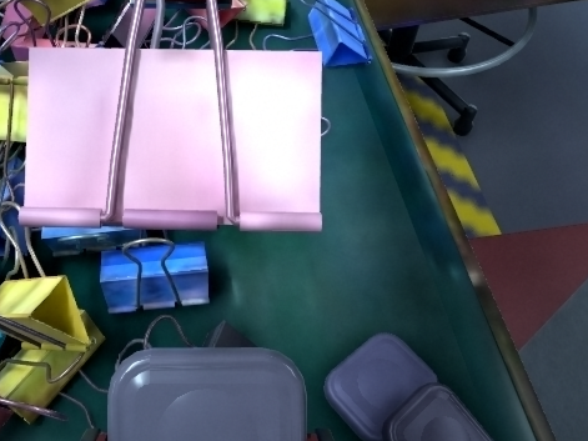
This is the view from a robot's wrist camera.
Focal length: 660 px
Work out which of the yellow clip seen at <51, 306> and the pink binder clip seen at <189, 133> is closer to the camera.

pink binder clip

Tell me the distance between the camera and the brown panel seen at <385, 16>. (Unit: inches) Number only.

38.8

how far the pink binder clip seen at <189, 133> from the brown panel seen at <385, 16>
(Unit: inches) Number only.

36.6

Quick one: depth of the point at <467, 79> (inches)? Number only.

60.5

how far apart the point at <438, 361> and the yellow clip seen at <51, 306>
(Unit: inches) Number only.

7.4

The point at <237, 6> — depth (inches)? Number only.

17.0

